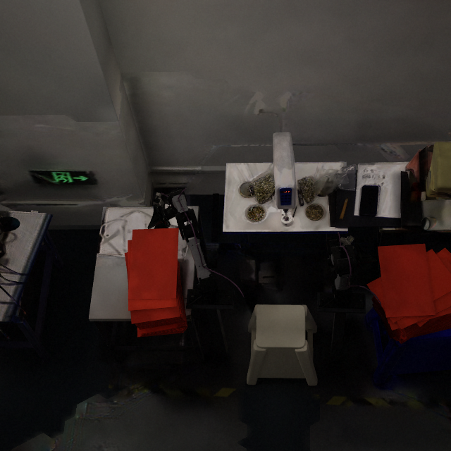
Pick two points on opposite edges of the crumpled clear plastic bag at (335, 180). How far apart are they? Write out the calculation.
Physical size ≈ 20.8 cm
Edge pixels: (315, 185), (355, 177)
Size in pixels = √((355 - 315)² + (185 - 177)²) = 41 px
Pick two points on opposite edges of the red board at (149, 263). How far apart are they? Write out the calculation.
Physical size ≈ 22.7 cm
Edge pixels: (130, 263), (177, 264)
Size in pixels = √((177 - 130)² + (264 - 263)²) = 47 px
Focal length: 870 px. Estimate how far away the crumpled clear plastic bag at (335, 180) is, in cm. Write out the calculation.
Depth = focal length · physical size / size in pixels = 870 · 20.8 / 41 = 441.4 cm
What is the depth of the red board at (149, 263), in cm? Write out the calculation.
Depth = focal length · physical size / size in pixels = 870 · 22.7 / 47 = 420.2 cm
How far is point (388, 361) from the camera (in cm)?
443.5
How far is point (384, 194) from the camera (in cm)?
434.3
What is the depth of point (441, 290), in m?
4.096
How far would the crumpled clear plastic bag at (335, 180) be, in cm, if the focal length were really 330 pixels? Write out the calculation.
Depth = focal length · physical size / size in pixels = 330 · 20.8 / 41 = 167.4 cm
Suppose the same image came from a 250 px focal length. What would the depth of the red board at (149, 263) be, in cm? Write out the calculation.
Depth = focal length · physical size / size in pixels = 250 · 22.7 / 47 = 120.7 cm
